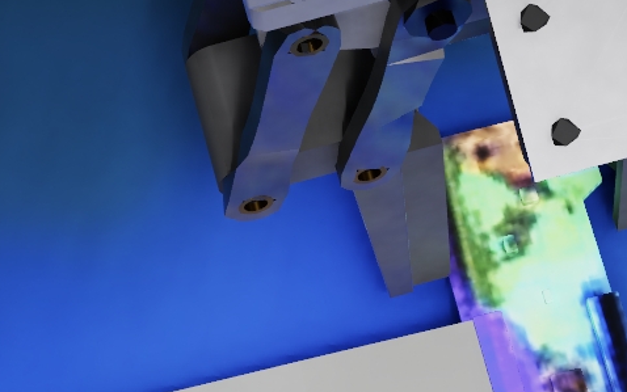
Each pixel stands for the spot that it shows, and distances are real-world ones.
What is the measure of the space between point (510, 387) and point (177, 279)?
0.230 ft

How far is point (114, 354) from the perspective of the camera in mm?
469

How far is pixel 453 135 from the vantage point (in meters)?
0.475

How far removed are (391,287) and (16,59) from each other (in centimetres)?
9.6

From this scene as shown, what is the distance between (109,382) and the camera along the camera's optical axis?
1.531 ft

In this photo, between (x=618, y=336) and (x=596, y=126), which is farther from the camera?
(x=618, y=336)

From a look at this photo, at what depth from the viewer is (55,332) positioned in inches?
18.58

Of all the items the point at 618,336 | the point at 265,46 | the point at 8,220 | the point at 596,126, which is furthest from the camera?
the point at 8,220

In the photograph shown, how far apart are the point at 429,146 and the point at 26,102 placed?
11.2 cm

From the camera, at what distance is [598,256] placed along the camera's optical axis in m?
0.461

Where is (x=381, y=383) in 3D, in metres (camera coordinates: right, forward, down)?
(0.012, 0.453, 0.035)

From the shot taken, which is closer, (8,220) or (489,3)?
(489,3)

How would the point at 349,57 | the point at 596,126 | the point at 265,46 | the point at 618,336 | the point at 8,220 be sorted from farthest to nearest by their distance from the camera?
the point at 8,220 → the point at 618,336 → the point at 349,57 → the point at 265,46 → the point at 596,126

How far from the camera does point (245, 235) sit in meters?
0.477

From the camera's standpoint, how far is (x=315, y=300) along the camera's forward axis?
47.0cm

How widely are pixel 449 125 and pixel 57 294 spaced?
0.274 feet

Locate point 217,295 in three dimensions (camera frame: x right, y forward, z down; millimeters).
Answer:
(-19, 472, 19)

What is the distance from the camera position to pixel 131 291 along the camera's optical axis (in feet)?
1.556

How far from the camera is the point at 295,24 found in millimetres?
357

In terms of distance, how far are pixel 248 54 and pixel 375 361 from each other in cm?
7.5

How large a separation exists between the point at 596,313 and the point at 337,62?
0.080 m

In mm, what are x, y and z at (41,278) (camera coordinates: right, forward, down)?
(-53, 477, 16)

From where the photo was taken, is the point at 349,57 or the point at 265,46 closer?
the point at 265,46
